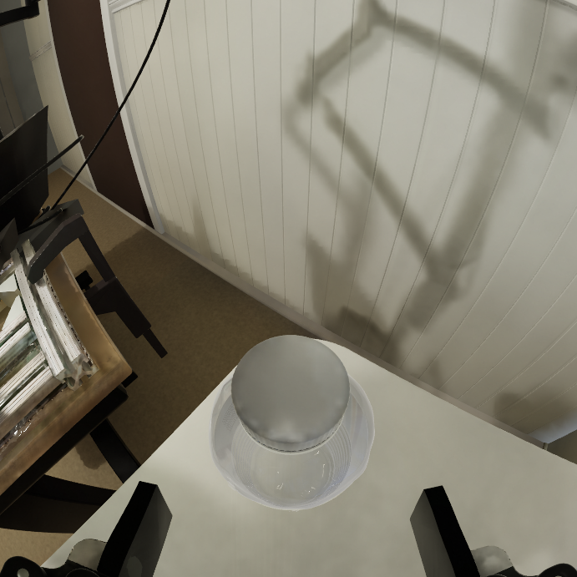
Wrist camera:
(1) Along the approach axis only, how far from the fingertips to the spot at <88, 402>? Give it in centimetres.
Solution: 12.8 centimetres
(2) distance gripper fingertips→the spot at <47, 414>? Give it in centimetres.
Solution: 27.3 centimetres
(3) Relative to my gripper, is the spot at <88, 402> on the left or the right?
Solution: Left
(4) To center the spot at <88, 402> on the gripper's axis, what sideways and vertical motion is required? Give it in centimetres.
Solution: Left 20.2 centimetres, then down 8.8 centimetres
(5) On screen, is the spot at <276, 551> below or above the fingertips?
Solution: Below
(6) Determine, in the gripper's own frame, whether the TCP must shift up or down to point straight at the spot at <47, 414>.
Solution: Down
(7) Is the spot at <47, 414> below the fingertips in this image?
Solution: No
